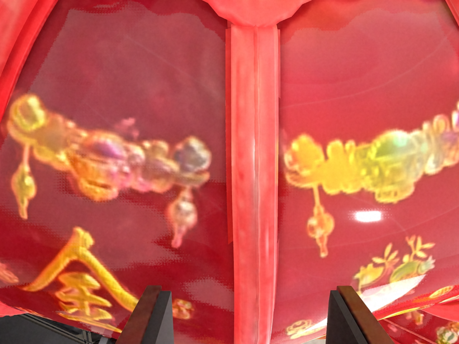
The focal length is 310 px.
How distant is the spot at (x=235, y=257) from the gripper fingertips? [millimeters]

25 millimeters

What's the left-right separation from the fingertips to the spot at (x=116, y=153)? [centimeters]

left by 4.8 centimeters

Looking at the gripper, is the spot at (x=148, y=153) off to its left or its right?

left

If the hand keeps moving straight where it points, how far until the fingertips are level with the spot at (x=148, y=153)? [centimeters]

3.5 centimeters

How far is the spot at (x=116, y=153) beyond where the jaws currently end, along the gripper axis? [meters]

0.037 meters

